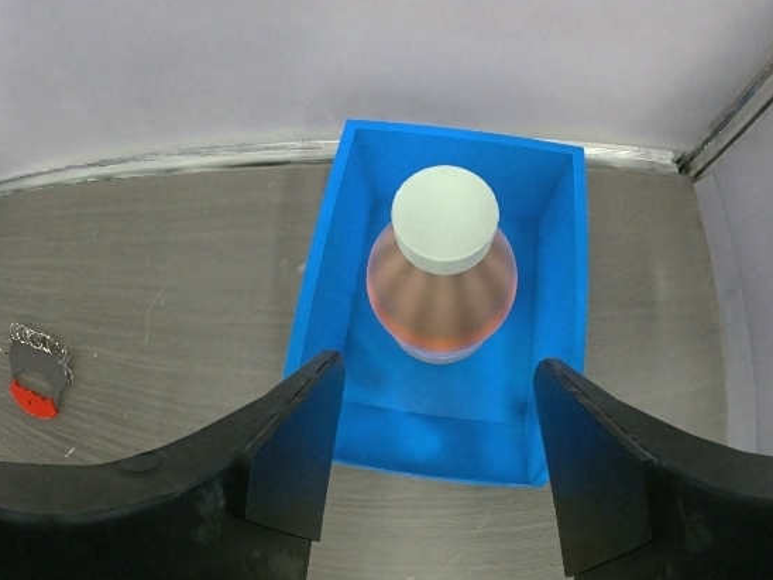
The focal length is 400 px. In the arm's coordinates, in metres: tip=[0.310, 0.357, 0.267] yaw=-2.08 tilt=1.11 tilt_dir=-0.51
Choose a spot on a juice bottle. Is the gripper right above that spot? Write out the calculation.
Juice bottle: at (461, 261)
Spot straight below the gripper: (437, 374)
Gap right in the picture ≈ 0.006 m
Gap up in the picture ≈ 0.030 m
Picture right, in the arm's axes = (cos(yaw), sin(yaw)) = (cos(-2.08), sin(-2.08)) = (-0.487, -0.873)
Picture up, in the arm's axes = (-sin(yaw), cos(yaw)) = (0.873, -0.487)
Move = gap right * picture right + gap up * picture up = 0.006 * (-0.487, -0.873) + 0.030 * (0.873, -0.487) = (0.023, -0.020) m
Target = tip + move = (0.310, 0.357) + (0.023, -0.020) = (0.333, 0.337) m
Distance to move = sqrt(0.023^2 + (-0.020)^2) = 0.030 m
Lined up (within 0.02 m)? 0.030 >= 0.02, so no
